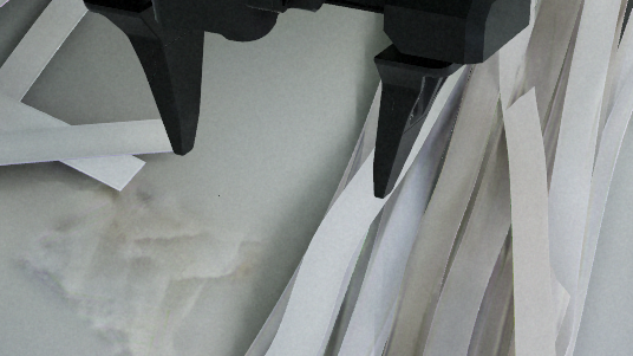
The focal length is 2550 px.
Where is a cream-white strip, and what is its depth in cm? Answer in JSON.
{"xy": [529, 151], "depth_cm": 110.5}
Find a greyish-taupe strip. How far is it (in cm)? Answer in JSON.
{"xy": [445, 347], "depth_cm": 103.1}
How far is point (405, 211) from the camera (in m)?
1.097
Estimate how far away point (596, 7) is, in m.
1.176
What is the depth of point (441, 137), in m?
1.128
